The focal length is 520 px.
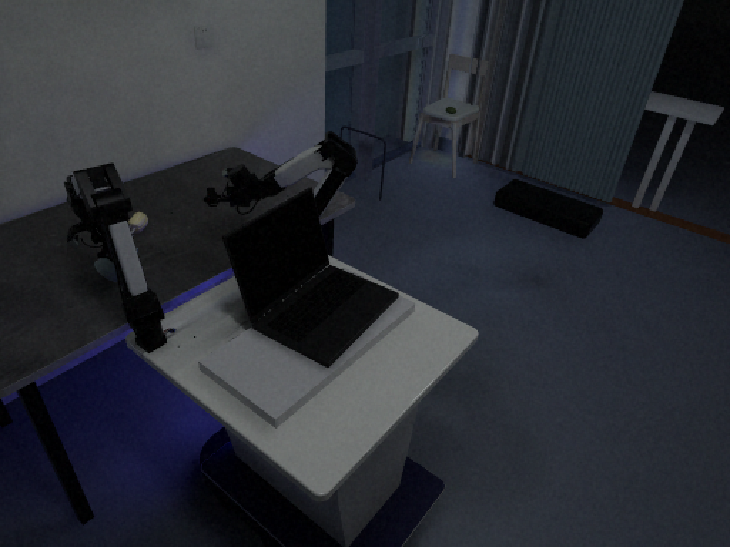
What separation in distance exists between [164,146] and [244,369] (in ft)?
4.320

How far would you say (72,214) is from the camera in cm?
186.2

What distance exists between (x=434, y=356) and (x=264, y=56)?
1.727 meters

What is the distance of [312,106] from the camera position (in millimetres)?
2791

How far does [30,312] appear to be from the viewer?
4.684 ft

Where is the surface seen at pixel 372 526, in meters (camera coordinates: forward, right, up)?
(1.608, 0.024, -0.788)

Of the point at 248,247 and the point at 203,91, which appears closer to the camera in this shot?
the point at 248,247

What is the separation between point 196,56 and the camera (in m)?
2.118

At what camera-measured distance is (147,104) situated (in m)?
2.036

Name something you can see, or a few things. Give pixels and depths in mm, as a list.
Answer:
- laptop computer (335, 321): 1391 mm

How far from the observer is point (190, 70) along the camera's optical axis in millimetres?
2123

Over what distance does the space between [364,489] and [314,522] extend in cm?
26.8

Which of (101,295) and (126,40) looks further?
(126,40)

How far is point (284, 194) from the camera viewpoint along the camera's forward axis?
6.881 ft

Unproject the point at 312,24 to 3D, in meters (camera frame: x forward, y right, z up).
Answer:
(2.553, -0.257, 1.230)

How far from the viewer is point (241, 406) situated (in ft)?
3.953

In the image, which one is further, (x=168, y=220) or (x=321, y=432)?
(x=168, y=220)

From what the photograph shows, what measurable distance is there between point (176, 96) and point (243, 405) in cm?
146.5
